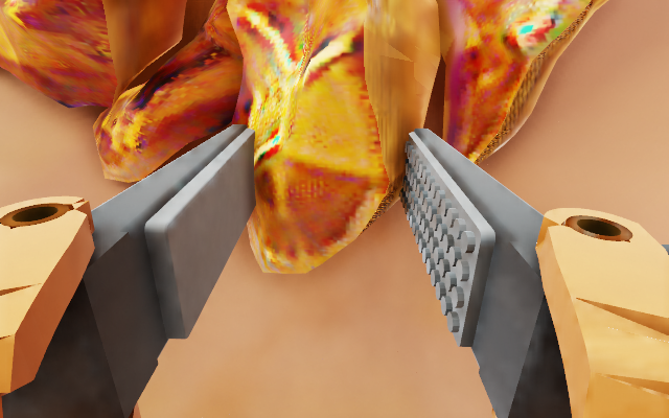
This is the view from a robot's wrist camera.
depth from camera for the spot at pixel (623, 190)
Answer in cm. No need to be exact.

15 cm.

What's the camera depth reading for the spot at pixel (212, 285)? Answer in cm. No need to be exact.

7 cm.

What depth does the camera see the spot at pixel (401, 53) at? Answer in cm. No need to be exact.

10 cm.

So how far is the spot at pixel (544, 103) from the spot at pixel (623, 190)? Answer in cm. No need to be exact.

5 cm.

In this photo, does the spot at pixel (424, 85) lie less than 6 cm from the point the shot was taken from? Write 1 for yes and 0 for no.

0

depth from camera for the spot at pixel (544, 103)
Answer in cm. No need to be exact.

14 cm.

